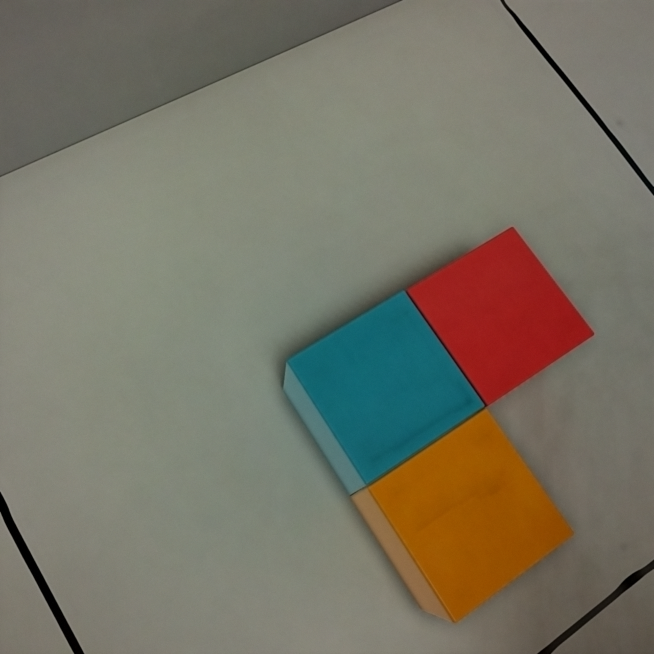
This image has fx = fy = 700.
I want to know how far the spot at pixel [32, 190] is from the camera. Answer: 24.2 centimetres
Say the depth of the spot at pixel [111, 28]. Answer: 20.9 centimetres
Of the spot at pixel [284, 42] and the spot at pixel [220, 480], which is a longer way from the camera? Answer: the spot at pixel [284, 42]
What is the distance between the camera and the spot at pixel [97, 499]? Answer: 21.3 centimetres
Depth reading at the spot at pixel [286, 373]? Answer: 20.1 centimetres
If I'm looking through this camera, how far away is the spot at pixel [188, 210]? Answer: 24.5 centimetres
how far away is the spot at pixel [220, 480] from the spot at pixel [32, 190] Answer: 12.0 centimetres
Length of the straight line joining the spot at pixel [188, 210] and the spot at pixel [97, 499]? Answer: 10.2 centimetres
